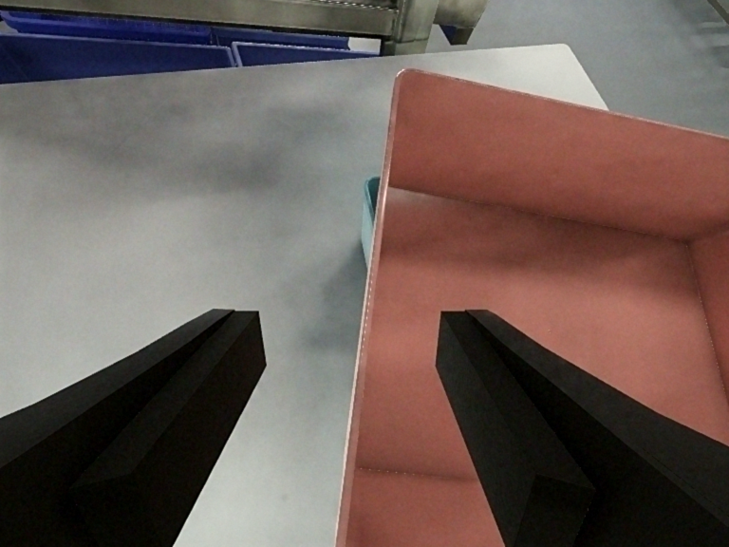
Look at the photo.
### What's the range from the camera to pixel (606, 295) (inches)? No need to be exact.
approx. 10 in

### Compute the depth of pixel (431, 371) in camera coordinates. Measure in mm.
approx. 213 mm

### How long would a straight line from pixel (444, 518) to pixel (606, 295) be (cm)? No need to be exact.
approx. 22 cm

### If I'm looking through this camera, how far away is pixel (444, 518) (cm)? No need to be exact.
approx. 14 cm

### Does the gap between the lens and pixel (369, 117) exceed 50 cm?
no

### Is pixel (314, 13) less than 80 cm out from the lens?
yes

